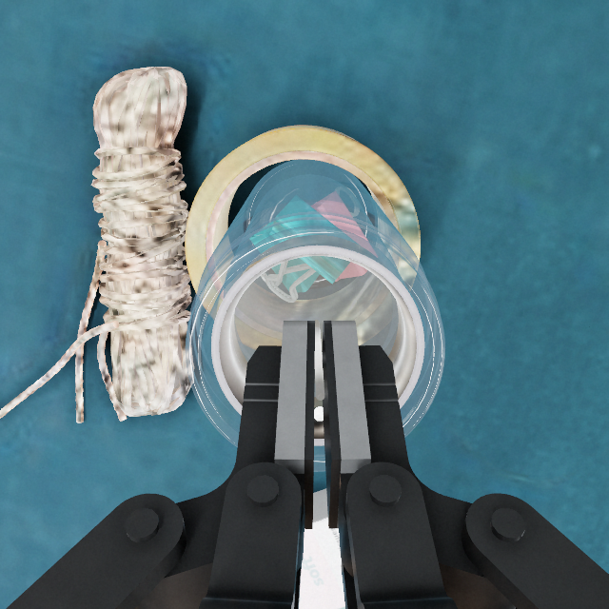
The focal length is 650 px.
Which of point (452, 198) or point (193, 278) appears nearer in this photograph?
point (193, 278)

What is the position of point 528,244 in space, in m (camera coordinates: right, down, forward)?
(0.115, -0.031, 0.333)

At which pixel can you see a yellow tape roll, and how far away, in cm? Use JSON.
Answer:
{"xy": [223, 186], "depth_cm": 26.9}

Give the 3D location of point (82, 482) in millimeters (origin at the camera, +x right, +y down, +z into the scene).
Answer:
(-128, 103, 373)

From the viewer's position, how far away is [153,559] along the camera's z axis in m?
0.094

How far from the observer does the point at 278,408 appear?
0.117 metres

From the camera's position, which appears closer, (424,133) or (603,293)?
(424,133)

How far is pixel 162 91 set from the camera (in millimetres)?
283

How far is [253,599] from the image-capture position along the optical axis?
89mm

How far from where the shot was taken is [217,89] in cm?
31.1

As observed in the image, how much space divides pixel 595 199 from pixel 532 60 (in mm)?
76

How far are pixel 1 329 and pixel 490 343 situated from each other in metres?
0.262

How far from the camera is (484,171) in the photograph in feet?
1.057

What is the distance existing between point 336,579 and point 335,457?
278 millimetres

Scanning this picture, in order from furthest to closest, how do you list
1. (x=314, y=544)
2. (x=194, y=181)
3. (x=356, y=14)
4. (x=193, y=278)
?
(x=314, y=544)
(x=194, y=181)
(x=356, y=14)
(x=193, y=278)

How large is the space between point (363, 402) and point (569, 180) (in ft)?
0.826

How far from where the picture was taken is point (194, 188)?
1.064ft

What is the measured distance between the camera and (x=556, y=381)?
35.5 centimetres
